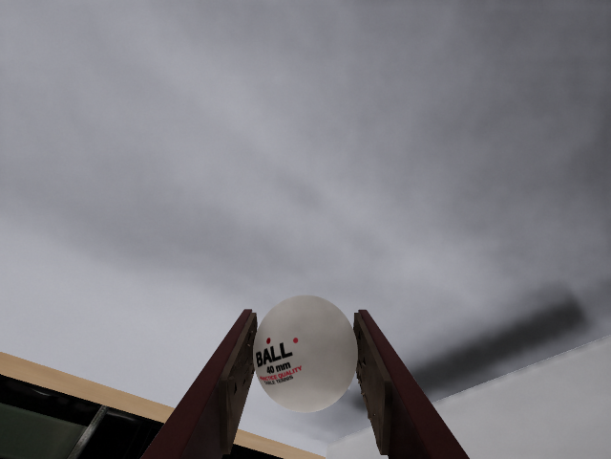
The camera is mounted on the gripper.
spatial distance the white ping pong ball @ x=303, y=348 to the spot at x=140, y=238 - 13.9 centimeters
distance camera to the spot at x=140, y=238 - 15.8 centimeters
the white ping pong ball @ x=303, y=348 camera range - 7.6 centimeters
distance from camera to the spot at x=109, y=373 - 23.6 centimeters
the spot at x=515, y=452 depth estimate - 13.9 centimeters
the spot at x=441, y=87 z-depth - 11.5 centimeters
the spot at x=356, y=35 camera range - 10.5 centimeters
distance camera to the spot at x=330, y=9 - 10.1 centimeters
